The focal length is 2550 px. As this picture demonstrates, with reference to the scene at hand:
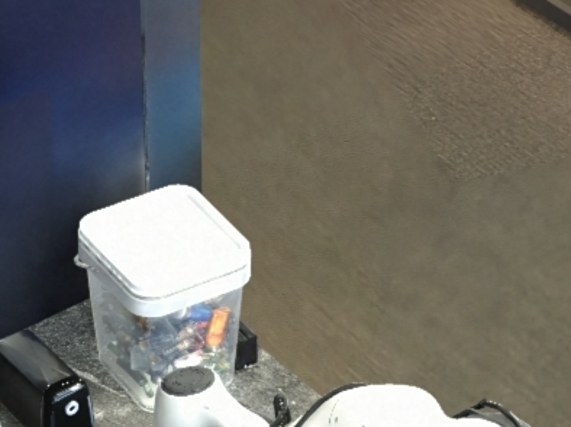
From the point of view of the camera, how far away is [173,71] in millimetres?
3761

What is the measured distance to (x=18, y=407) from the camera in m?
3.635

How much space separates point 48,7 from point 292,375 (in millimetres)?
657

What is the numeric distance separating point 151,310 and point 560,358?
1.735 m

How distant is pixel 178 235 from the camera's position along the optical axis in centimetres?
361.9

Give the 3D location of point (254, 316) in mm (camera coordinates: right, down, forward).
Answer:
(-64, 210, 5190)

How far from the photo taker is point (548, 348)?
511.8cm

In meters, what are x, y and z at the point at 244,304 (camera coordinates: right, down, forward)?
(-0.085, 0.187, 5.219)

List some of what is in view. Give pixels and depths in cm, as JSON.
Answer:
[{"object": "clear plastic bin", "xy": [158, 335], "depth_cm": 357.3}]

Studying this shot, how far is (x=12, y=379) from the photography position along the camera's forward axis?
3.625 meters

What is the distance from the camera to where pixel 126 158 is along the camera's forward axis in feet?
12.417

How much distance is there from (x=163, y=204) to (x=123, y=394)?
0.931ft

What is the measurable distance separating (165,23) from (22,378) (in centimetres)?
55.5

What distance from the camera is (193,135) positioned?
3.858m

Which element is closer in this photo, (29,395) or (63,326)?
(29,395)

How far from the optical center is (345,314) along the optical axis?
5.196m
